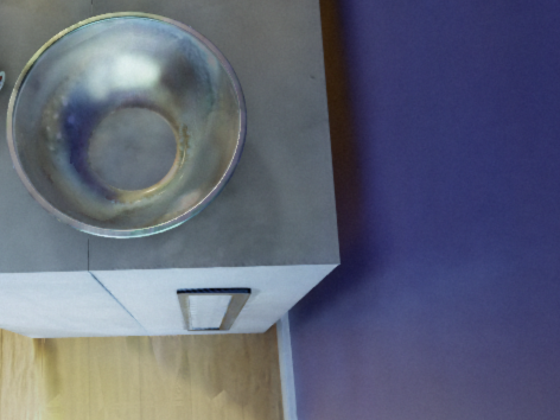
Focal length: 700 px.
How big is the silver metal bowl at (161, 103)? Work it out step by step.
Physical size ≈ 19.6 cm
Edge pixels: (6, 124), (246, 124)
Apparent size = 246 − 6 = 240 px
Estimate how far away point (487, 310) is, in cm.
38.3
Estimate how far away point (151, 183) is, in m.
0.64
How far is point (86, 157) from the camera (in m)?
0.64
